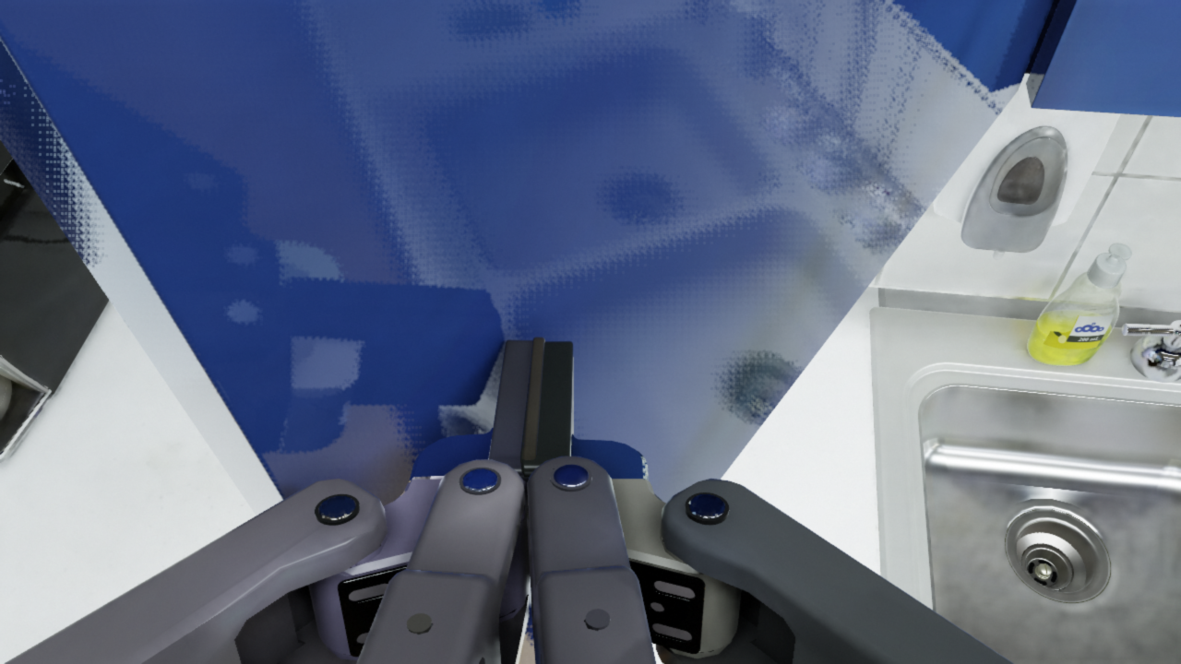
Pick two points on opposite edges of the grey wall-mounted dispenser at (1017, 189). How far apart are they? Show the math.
True size ≈ 8.1 cm
Endpoints: (981, 173), (1058, 209)
Apparent size = √((1058 − 981)² + (209 − 173)²) = 85 px
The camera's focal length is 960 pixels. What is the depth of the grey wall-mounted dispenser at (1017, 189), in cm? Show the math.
Depth = focal length × true size / apparent size = 960 × 8.1 / 85 = 91.5 cm
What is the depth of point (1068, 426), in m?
1.103
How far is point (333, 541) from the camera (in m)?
0.122
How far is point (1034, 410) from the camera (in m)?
1.091
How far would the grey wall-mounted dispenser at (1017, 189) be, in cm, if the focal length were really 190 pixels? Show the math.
Depth = focal length × true size / apparent size = 190 × 8.1 / 85 = 18.1 cm
